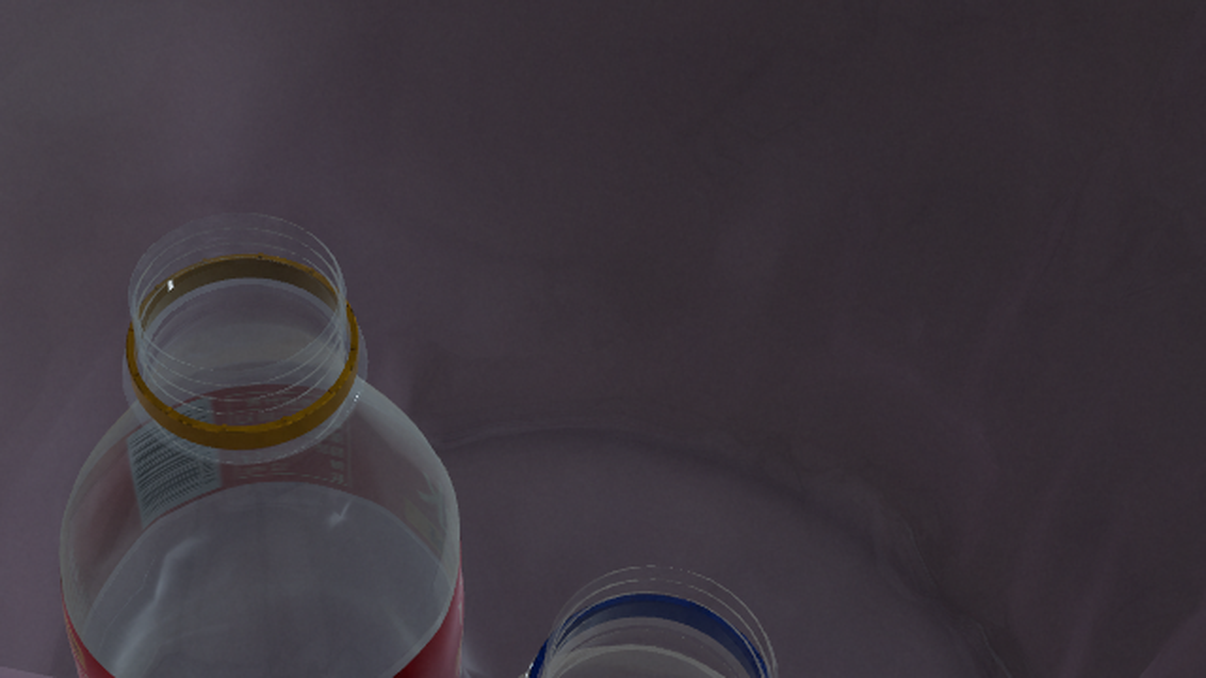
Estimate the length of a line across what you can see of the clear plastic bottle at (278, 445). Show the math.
Actual size: about 4.8 cm
Edges: (96, 445), (429, 445)
Size in the image = 429 - 96 = 333 px
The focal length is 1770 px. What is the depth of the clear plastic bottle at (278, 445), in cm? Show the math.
Depth = focal length * actual size / size in the image = 1770 * 4.8 / 333 = 25.5 cm
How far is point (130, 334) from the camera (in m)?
0.230
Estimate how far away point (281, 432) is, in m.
0.224
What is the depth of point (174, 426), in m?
0.224
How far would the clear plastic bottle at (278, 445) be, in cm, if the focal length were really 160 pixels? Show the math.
Depth = focal length * actual size / size in the image = 160 * 4.8 / 333 = 2.3 cm
